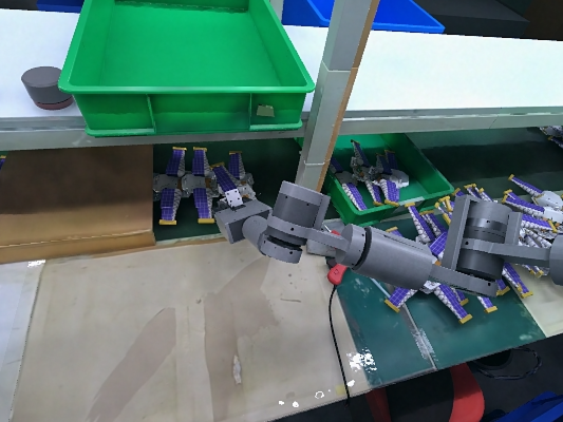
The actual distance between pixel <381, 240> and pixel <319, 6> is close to 2.041 m.
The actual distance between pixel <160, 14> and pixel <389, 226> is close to 0.826 m.
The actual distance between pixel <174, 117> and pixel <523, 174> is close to 1.305 m.
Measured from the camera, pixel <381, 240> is 0.436 m away.
